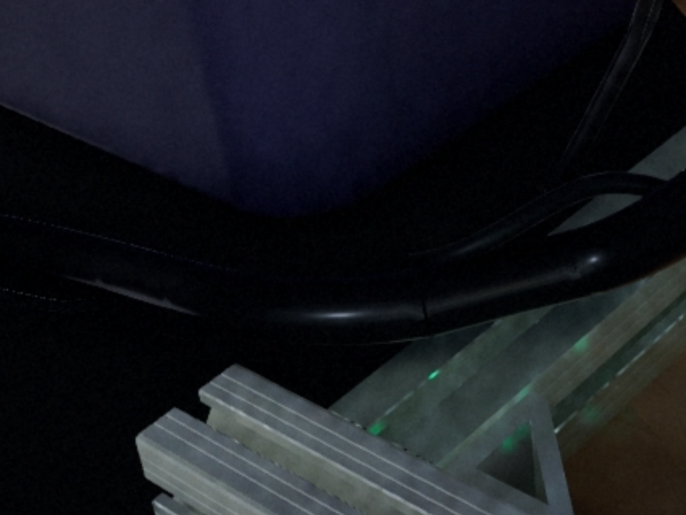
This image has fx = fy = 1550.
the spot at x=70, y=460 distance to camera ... 0.453 m
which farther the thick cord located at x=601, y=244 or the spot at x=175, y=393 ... the spot at x=175, y=393
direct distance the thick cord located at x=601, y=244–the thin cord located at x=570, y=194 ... 0.018 m
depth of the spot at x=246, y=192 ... 0.541 m
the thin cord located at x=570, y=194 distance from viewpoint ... 0.417 m
